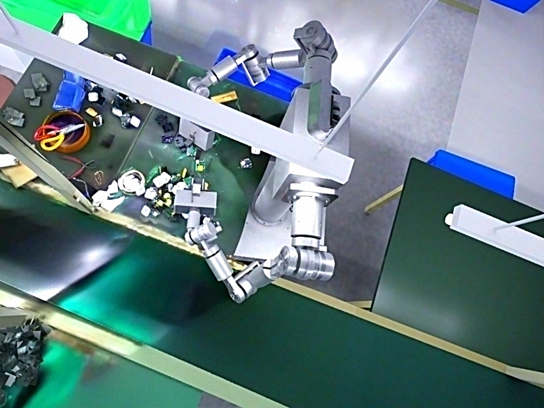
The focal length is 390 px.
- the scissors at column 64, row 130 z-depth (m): 1.61
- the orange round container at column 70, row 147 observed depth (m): 1.62
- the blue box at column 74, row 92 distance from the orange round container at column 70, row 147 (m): 0.25
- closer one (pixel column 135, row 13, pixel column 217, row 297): pixel column 217, row 297
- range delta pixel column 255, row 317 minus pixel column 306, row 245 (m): 0.49
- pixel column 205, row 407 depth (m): 2.15
